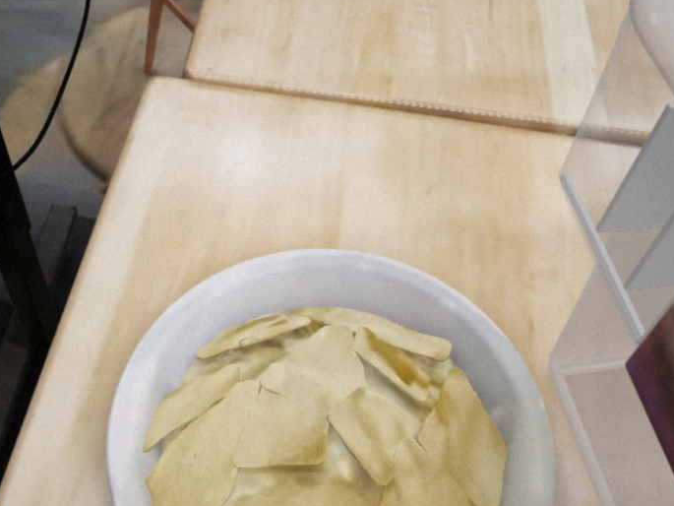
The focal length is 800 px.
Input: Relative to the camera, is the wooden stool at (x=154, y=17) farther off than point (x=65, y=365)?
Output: yes
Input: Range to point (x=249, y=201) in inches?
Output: 13.1
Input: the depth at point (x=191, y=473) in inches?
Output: 9.2
